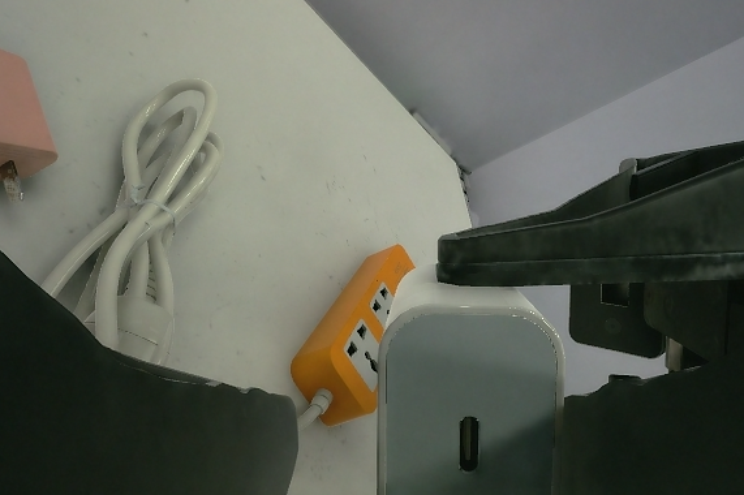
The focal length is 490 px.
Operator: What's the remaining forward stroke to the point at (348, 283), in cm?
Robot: 26.5 centimeters forward.
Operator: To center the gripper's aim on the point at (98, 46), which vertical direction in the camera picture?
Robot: Nudge it up.
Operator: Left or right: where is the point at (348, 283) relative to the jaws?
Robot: Left, that's it.
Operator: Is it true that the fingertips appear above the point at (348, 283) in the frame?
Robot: No.
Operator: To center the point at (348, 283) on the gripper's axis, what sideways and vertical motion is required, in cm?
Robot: It's 4.5 centimeters left and 9.8 centimeters down in the gripper's frame.
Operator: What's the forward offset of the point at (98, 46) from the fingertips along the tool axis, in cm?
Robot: The point at (98, 46) is 20.2 centimeters ahead.
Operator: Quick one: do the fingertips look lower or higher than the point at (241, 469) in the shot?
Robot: The fingertips are higher in the shot.
